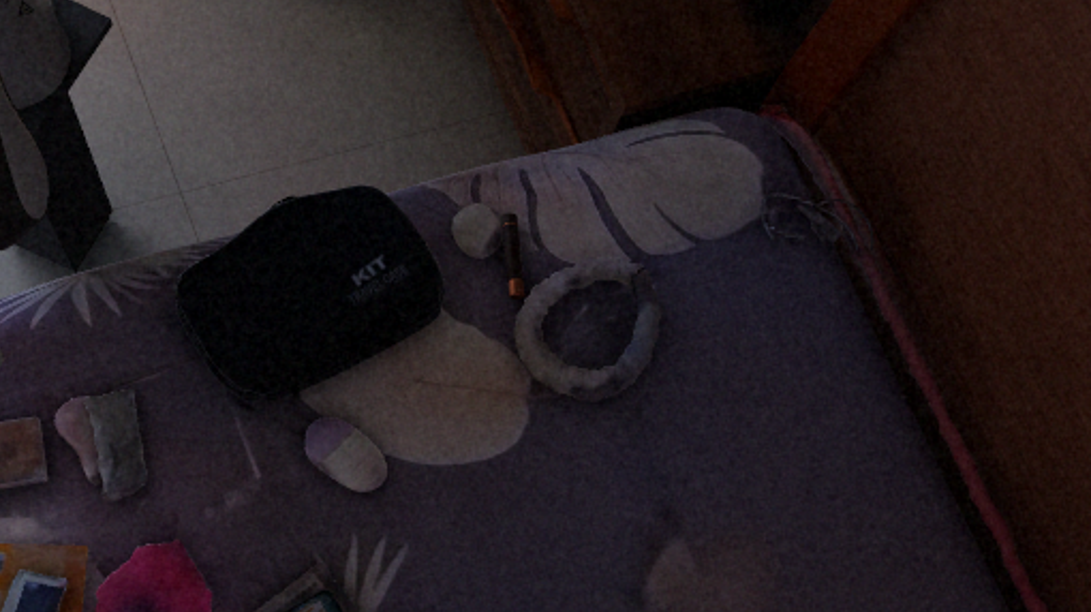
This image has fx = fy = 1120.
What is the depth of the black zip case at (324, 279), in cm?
119.2
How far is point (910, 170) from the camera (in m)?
1.336
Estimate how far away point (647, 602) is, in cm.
123.4
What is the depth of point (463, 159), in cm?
184.0
